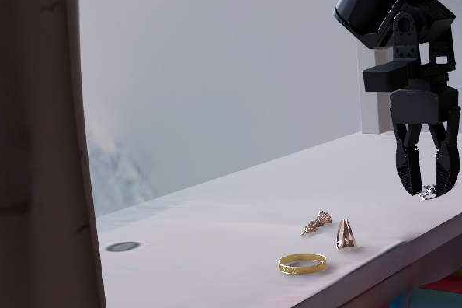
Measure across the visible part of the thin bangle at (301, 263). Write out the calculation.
True size ≈ 6.0 cm
Endpoints: (278, 266), (326, 261)
Apparent size = √((326 − 278)² + (266 − 261)²) = 48 px
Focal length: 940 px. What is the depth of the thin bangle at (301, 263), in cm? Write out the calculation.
Depth = focal length × true size ÷ apparent size = 940 × 6.0 ÷ 48 = 117.5 cm
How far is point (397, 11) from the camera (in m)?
1.272
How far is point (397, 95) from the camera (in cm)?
130.9
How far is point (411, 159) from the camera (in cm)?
134.7
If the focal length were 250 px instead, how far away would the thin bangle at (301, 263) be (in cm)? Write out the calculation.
Depth = focal length × true size ÷ apparent size = 250 × 6.0 ÷ 48 = 31.2 cm
